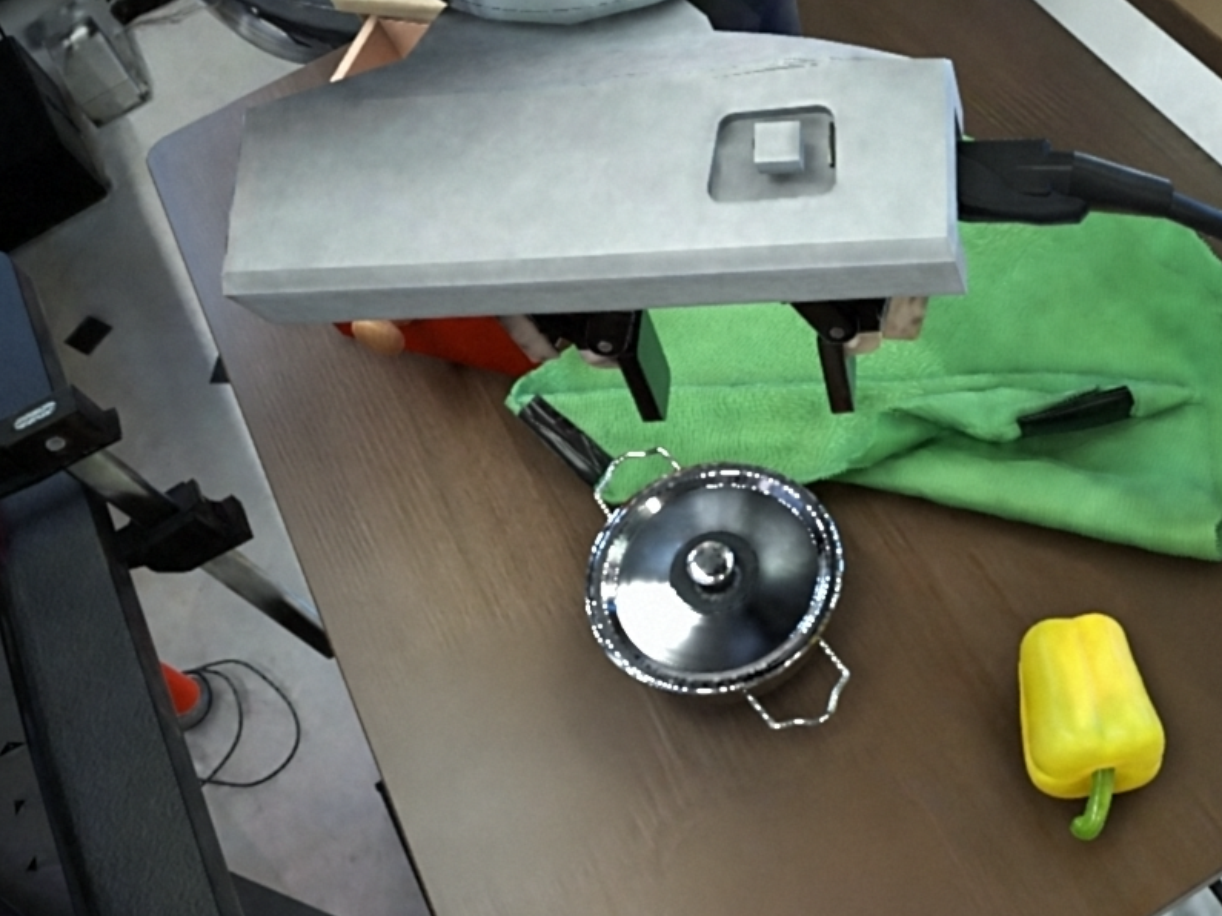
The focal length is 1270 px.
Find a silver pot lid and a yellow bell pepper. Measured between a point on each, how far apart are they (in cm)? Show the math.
Silver pot lid: at (738, 597), depth ≈ 47.9 cm
Yellow bell pepper: at (1084, 670), depth ≈ 43.4 cm
Difference across the image ≈ 12.2 cm
Depth difference = 47.9 - 43.4 = 4.5 cm
Straight-line distance = √(difference across the image² + depth difference²) = √(12.2² + 4.5²) = 13.0 cm
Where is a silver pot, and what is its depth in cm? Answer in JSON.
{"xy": [703, 698], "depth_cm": 48.3}
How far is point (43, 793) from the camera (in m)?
0.471
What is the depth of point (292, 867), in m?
1.255
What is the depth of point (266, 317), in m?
0.243
